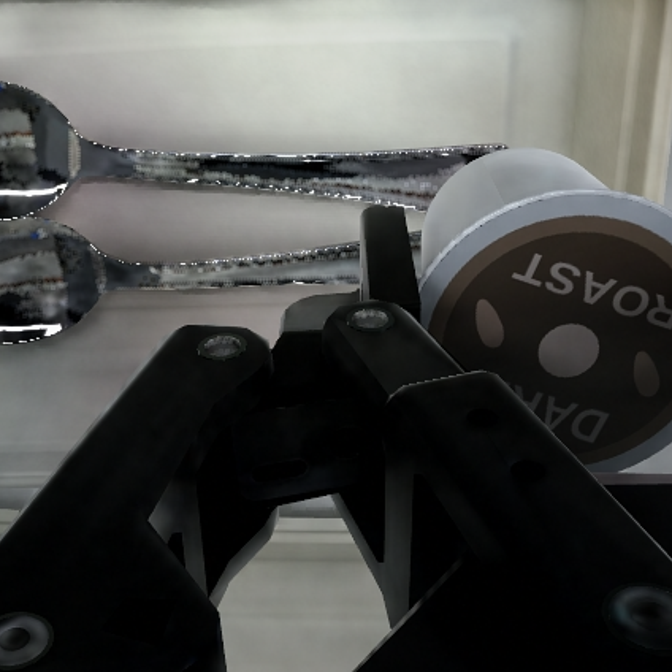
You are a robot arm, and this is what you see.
forward reach from the jaw tips to the metal spoon at x=16, y=284: 0.09 m
the metal spoon at x=16, y=284 horizontal side vs hand: left
